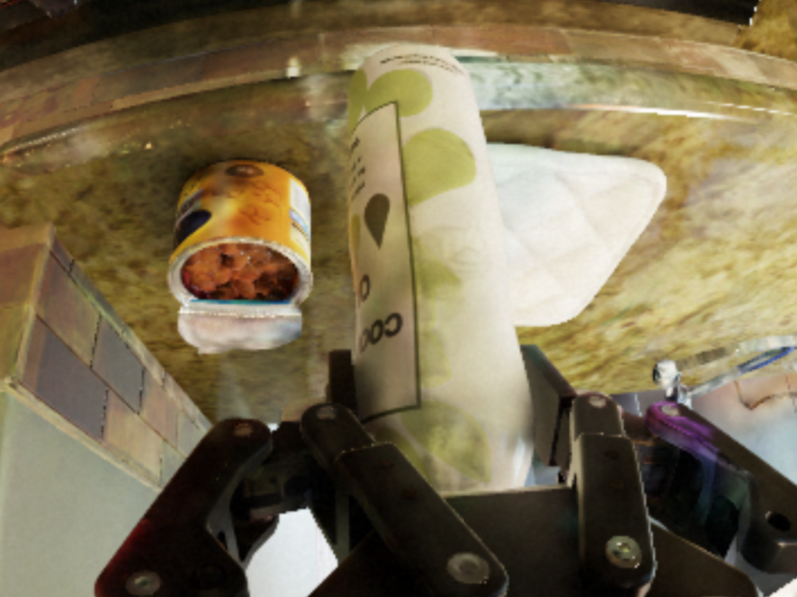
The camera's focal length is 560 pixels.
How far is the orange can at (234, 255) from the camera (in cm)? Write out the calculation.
Actual size ≈ 7.7 cm
Edges: (171, 257), (310, 253)
Size in the image = √((310 - 171)² + (257 - 253)²) = 139 px
Distance = focal length · actual size / size in the image = 560 · 7.7 / 139 = 31.0 cm
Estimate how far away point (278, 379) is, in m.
0.592
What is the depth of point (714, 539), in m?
0.105
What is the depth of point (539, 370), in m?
0.148
